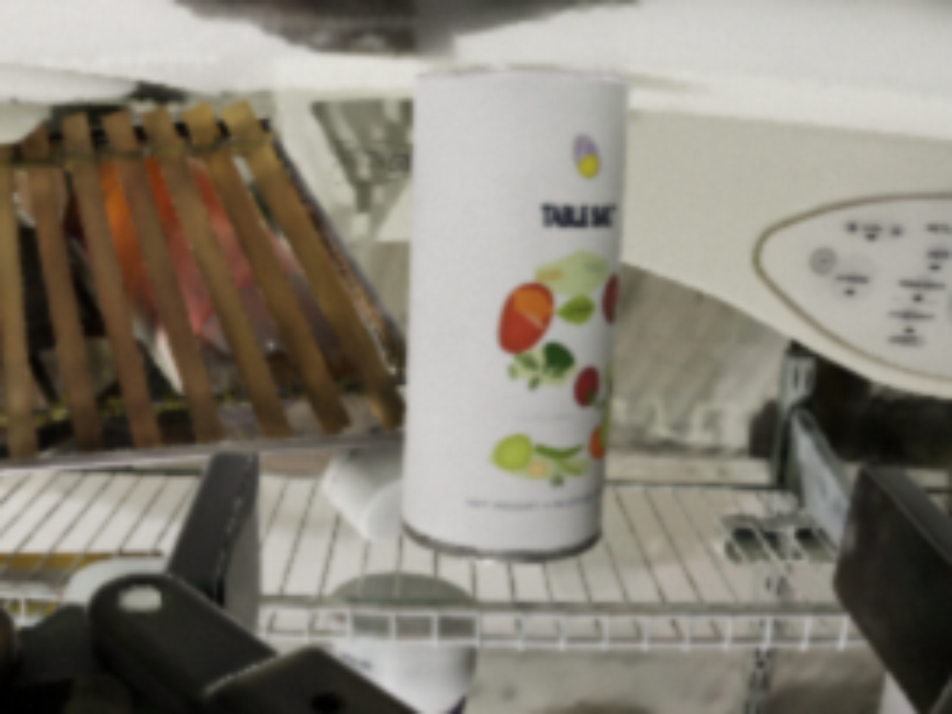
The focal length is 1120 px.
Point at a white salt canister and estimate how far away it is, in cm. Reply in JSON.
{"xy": [523, 404], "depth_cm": 20.2}
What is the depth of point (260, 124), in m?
0.340
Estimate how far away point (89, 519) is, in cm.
100.9
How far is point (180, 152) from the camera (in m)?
0.330
